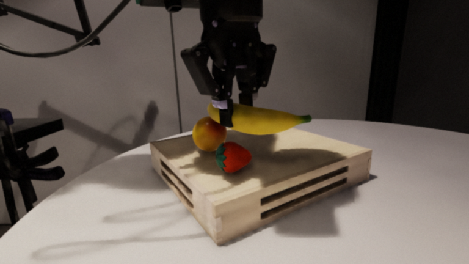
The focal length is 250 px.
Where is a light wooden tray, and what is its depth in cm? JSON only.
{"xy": [206, 195], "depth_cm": 29.6}
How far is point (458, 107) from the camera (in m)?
0.878
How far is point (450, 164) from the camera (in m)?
0.487
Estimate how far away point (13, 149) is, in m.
0.517
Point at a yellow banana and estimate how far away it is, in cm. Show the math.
Pixel: (256, 115)
Edge pixels: (268, 134), (272, 109)
Apparent span = sqrt((272 - 268)^2 + (134 - 109)^2) = 25 px
Real span: about 3.0 cm
Distance = focal length * real span / apparent span = 250 * 3.0 / 25 = 30.0 cm
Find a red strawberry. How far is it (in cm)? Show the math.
Pixel: (229, 157)
Edge pixels: (219, 145), (242, 167)
Apparent span = sqrt((242 - 219)^2 + (167 - 145)^2) = 32 px
Real span: about 4.3 cm
Distance = focal length * real span / apparent span = 250 * 4.3 / 32 = 33.6 cm
